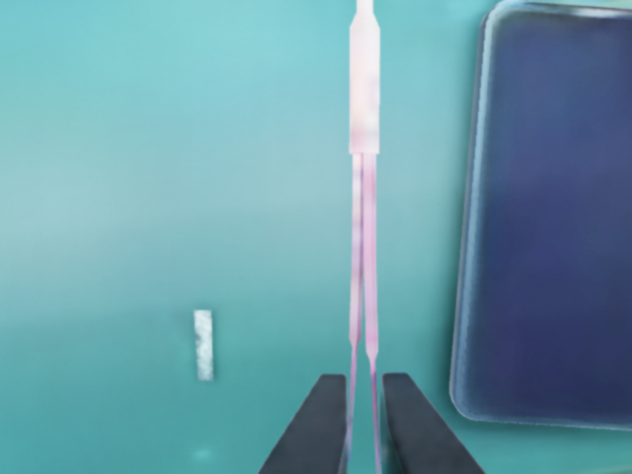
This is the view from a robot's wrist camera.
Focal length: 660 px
The white scrap seen at 203,352 lies at roughly 25.3 cm from the camera.
The depth at the dark phone seen at 610,94 is 23.2 cm.
The 3D distance between the dark phone seen at 610,94 and the white scrap seen at 203,352 comes to 17.8 cm.
Pixel 224,127 is at a depth of 24.8 cm.
A string stretched from pixel 319,238 to pixel 224,127 would measure 5.5 cm.
Pixel 566,94 is at a depth of 23.3 cm.
